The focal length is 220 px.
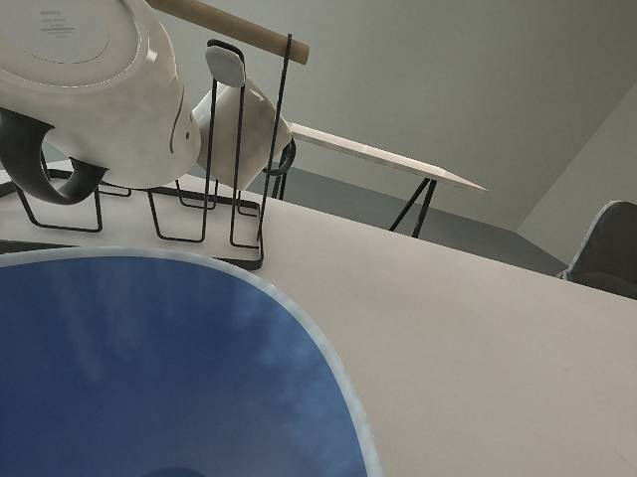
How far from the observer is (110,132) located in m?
0.111

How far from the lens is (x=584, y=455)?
5.65 inches

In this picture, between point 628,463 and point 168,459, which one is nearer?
point 168,459

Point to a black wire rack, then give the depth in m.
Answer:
[231,74], 0.139 m

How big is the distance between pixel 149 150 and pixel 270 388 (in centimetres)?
15.5

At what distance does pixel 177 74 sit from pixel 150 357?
145 millimetres

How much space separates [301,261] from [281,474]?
0.190 meters

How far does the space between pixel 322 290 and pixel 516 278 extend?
35.0cm

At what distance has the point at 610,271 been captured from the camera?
810 mm

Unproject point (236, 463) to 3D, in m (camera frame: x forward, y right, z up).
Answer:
(0.076, -0.028, -0.078)

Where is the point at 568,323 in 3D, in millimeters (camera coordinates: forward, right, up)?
(282, 321, -109)

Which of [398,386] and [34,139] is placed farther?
[398,386]

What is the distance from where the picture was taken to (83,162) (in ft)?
0.450

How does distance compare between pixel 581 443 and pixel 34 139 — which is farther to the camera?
pixel 581 443

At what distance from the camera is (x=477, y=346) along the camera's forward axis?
0.203 m

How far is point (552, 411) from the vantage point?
0.542 feet

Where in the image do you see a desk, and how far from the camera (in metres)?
[444,177], 1.223 metres

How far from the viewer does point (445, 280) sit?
291 millimetres

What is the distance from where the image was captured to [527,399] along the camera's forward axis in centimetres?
16.8
